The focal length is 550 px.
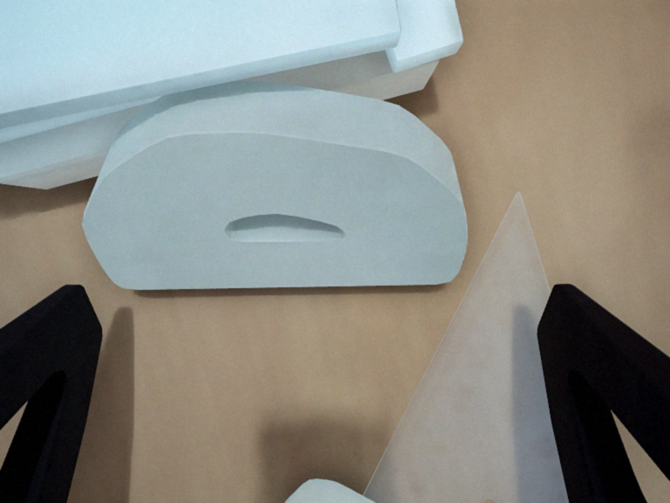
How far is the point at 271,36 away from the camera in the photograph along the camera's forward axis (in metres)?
0.083

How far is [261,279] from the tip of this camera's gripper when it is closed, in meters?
0.016

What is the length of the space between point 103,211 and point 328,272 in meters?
0.044

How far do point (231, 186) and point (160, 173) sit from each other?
0.012m

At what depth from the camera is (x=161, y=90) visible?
0.087 metres

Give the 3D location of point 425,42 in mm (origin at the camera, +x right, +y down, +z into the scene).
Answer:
(16, -36, 96)

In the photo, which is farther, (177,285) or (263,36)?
(177,285)

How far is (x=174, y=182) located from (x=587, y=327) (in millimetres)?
71

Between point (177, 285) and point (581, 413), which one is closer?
point (581, 413)

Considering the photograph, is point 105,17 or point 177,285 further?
point 177,285

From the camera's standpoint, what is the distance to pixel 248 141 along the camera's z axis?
86 millimetres

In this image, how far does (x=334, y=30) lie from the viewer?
0.272 ft

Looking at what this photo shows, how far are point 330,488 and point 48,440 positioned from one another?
59 millimetres

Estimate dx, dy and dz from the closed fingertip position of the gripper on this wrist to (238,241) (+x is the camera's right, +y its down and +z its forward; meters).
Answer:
(-0.015, -0.012, 0.001)

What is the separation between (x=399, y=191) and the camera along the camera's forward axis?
0.311ft

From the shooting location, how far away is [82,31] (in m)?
0.083

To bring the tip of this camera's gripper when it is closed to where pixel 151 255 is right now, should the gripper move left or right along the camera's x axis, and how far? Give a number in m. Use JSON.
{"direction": "left", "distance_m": 0.033}

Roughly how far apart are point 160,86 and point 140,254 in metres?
0.035

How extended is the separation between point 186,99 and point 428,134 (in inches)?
1.69

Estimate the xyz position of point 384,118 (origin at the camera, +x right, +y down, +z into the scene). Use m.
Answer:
(0.008, -0.023, 0.094)

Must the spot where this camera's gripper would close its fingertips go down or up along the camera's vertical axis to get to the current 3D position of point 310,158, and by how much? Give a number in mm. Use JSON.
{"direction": "up", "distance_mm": 25}

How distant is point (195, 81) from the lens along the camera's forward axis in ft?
0.283

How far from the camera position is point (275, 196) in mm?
95

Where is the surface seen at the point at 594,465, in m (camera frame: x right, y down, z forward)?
(0.041, 0.034, 0.088)

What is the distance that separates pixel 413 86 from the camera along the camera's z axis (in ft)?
0.387
